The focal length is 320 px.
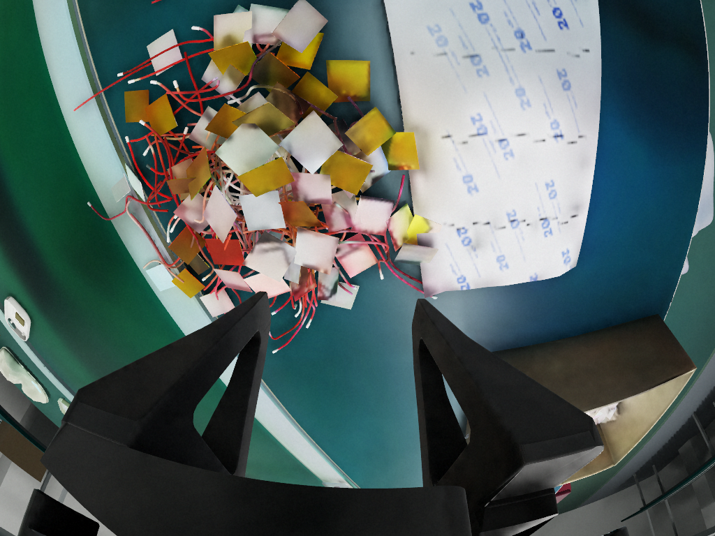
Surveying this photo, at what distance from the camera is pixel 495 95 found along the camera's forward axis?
141mm

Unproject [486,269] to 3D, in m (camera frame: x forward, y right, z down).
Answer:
(0.200, 0.084, 0.001)

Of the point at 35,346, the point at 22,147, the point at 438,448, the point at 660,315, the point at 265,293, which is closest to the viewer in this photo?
the point at 438,448

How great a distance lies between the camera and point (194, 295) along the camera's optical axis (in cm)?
22.6

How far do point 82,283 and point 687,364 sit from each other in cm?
58.0

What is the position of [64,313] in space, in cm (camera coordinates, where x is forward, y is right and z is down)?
(27.0, -35.0, 5.4)

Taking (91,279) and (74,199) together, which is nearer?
(74,199)

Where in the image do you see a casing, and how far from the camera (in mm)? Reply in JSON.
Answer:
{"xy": [23, 324], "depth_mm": 294}

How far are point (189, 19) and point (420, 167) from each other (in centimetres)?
16.0

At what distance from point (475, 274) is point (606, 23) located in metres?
0.189

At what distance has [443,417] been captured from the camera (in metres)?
0.091

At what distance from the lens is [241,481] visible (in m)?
0.035

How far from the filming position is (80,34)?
0.115 metres

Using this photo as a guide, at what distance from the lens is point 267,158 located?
13.9cm

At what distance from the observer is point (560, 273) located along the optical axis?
0.201 m

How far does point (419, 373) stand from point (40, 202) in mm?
338

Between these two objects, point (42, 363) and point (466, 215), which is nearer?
point (466, 215)

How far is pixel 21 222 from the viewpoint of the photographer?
202 millimetres
